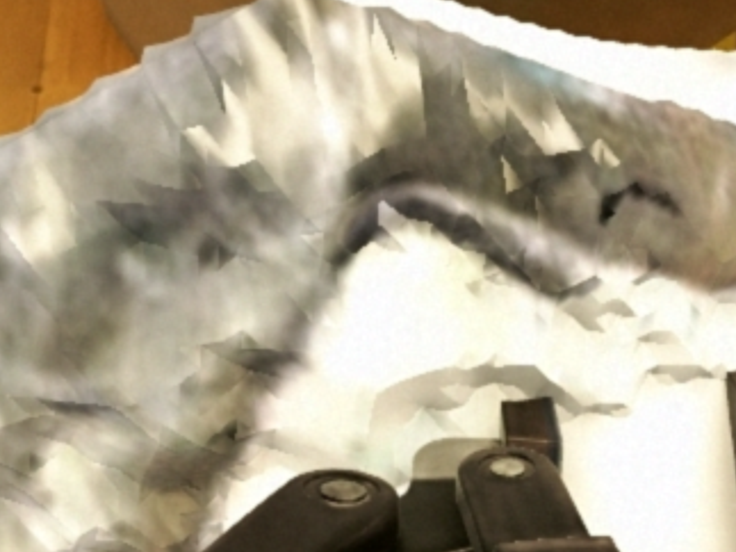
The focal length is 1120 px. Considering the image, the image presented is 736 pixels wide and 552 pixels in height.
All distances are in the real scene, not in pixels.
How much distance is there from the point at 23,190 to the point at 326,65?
0.119 feet

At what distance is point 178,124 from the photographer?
124mm

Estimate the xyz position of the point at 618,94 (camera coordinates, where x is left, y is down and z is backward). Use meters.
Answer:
(-0.032, -0.023, -0.143)

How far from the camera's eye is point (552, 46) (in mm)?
182

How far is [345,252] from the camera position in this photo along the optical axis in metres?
0.13

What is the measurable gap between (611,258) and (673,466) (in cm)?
3.0

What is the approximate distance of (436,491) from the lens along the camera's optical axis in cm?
13.1

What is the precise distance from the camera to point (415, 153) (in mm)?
129

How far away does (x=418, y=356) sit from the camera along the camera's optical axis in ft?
0.44

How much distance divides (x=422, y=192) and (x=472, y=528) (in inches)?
1.57

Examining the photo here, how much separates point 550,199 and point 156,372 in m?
0.05

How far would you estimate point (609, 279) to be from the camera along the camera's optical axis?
14.2 centimetres

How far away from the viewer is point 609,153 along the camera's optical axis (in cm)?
13.8

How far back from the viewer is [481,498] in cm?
11.8

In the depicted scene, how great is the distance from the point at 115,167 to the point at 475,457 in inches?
2.04

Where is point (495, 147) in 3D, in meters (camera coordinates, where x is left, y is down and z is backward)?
(-0.016, -0.016, -0.136)

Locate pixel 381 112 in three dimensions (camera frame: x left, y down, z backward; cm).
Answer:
(-0.2, -1.9, -12.9)

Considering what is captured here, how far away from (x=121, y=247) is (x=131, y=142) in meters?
0.01
